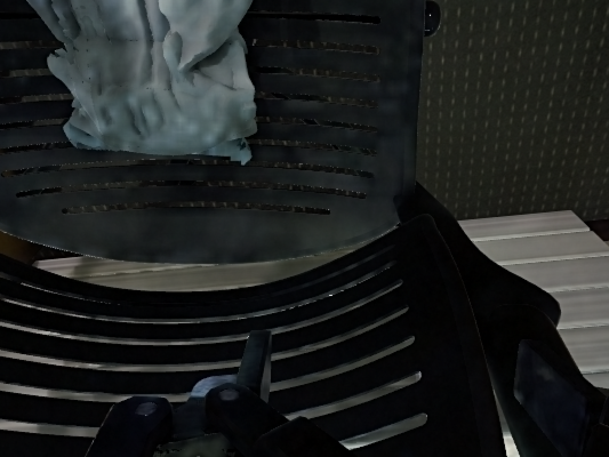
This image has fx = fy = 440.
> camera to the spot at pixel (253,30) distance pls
419mm
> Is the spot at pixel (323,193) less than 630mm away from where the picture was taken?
yes
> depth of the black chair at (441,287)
307mm
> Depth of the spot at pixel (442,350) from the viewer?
278mm
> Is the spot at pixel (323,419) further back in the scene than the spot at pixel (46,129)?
no
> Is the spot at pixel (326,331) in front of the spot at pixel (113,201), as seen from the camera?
yes
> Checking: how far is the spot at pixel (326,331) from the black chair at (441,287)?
94mm
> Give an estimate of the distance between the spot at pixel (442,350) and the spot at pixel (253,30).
330mm
